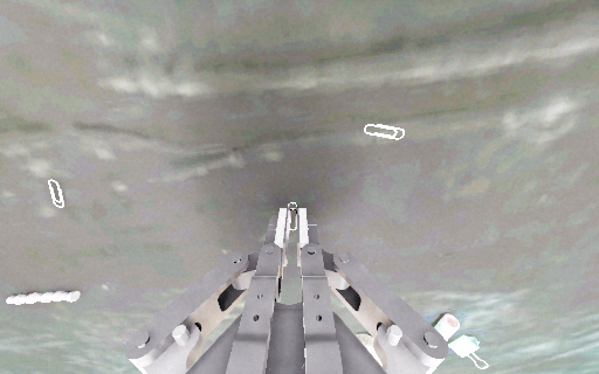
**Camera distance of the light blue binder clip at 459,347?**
It's 29.8cm away.

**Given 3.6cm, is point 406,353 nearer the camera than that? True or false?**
false

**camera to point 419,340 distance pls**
It's 8.3cm away.

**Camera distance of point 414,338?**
Depth: 8.3cm.

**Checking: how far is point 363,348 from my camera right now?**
Maybe 8.2cm.

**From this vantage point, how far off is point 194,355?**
It's about 8.9cm away.

